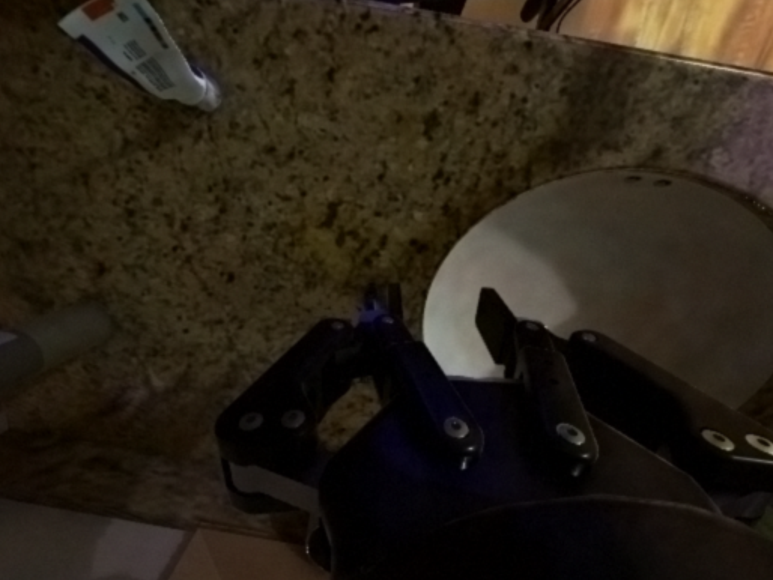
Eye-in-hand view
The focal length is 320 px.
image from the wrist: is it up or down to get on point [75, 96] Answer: up
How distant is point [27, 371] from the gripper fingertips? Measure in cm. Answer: 38.6
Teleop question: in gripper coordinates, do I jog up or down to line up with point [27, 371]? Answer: down
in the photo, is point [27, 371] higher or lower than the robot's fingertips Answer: lower
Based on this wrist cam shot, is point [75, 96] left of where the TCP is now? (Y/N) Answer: Y
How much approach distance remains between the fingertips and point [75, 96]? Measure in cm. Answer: 20.6
